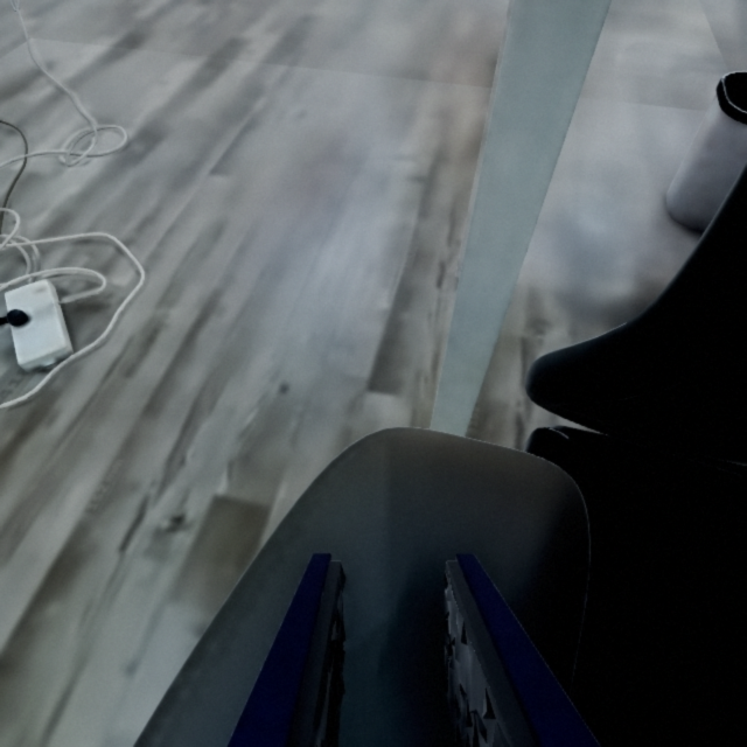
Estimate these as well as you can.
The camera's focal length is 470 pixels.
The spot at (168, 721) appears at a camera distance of eleven centimetres.
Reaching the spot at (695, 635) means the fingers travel nineteen centimetres right, eleven centimetres down and nineteen centimetres forward.
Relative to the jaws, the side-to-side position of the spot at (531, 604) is four centimetres right.
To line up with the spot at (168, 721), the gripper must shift left.
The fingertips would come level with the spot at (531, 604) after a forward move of three centimetres.
